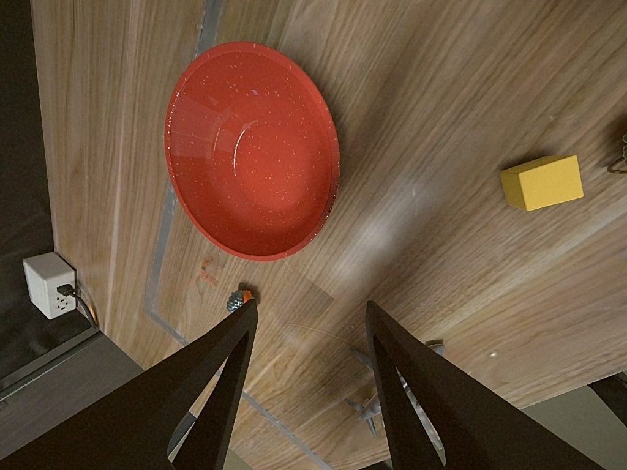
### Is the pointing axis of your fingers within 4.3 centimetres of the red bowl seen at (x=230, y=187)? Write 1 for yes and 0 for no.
0

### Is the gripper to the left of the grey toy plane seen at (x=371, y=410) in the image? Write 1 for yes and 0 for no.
1

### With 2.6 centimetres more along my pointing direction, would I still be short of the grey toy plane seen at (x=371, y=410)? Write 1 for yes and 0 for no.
1

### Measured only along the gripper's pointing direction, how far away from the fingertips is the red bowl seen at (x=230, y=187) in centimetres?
14.6

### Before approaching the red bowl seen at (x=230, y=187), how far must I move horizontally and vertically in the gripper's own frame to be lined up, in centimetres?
left 9.3, then up 3.1

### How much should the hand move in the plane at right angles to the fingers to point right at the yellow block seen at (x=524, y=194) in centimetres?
right 13.8, then up 4.7

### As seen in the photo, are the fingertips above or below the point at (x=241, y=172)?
below

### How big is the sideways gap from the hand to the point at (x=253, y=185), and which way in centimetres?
left 6.7

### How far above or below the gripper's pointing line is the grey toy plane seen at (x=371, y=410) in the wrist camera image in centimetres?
down 19.6

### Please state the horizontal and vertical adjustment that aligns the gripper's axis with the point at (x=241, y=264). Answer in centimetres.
left 9.8, then down 7.4

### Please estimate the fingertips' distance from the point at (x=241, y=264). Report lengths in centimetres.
19.3

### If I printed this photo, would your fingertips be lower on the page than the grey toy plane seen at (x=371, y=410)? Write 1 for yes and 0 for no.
0

